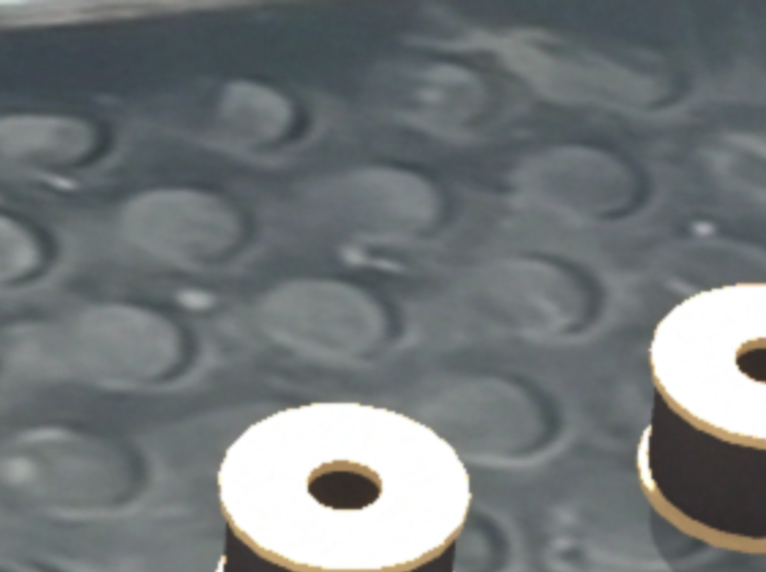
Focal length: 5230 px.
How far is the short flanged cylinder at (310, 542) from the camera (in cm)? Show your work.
True span: about 2.4 cm
Opposite edges: (226, 538), (454, 550)
Span in pixels = sqrt((454 - 226)^2 + (550 - 538)^2) = 228 px
Depth = focal length * true span / span in pixels = 5230 * 2.4 / 228 = 55.1 cm
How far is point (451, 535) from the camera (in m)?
0.538
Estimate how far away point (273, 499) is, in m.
0.539
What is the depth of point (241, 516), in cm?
53.7
